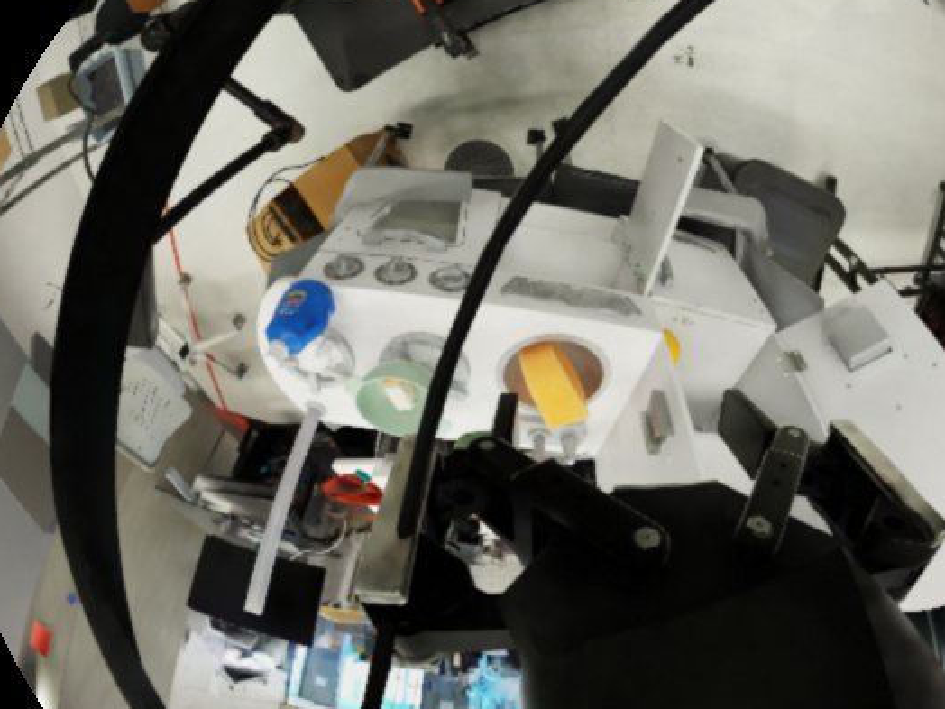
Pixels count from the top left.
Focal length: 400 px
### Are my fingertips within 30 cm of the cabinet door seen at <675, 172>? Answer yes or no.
no

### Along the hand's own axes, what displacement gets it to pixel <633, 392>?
right by 10.7 cm, down by 17.3 cm and forward by 38.5 cm

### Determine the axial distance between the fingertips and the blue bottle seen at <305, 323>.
about 23.4 cm

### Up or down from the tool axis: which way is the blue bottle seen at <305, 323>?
down

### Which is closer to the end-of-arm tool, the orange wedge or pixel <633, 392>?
the orange wedge

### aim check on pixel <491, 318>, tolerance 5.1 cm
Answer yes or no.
no

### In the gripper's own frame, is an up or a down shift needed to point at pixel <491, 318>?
down

